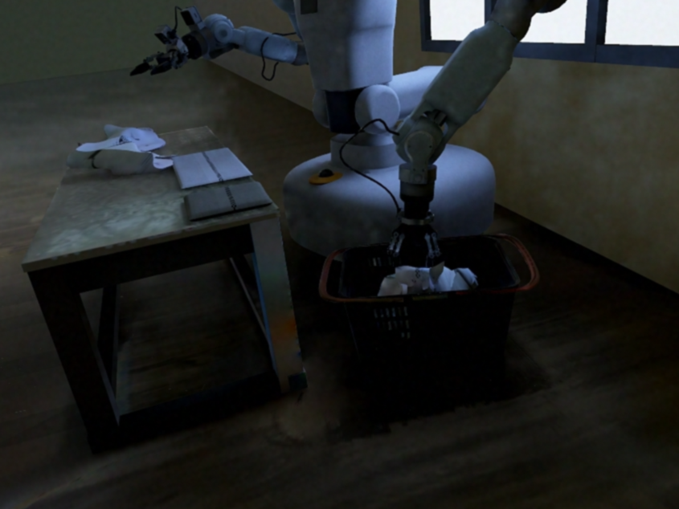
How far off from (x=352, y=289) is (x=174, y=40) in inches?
33.77

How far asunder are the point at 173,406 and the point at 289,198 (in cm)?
70.1

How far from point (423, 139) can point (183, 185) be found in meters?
0.490

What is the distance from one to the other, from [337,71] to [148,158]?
0.499 meters

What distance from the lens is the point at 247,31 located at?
1.620 meters

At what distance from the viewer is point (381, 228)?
135.5 cm

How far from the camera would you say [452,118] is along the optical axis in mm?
1042

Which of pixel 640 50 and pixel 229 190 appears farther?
pixel 640 50

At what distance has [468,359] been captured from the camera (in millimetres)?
1116

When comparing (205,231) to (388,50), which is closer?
(205,231)

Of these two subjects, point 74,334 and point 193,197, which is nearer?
point 74,334

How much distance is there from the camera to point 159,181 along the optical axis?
1.219 metres

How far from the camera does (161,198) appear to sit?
3.571 feet

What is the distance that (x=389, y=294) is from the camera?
1.112 metres

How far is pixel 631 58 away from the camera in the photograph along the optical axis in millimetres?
1218

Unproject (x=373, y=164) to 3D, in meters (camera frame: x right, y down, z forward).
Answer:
(0.089, -0.238, 1.456)

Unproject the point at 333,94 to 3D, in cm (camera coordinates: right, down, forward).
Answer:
(-1.6, -41.6, 143.2)
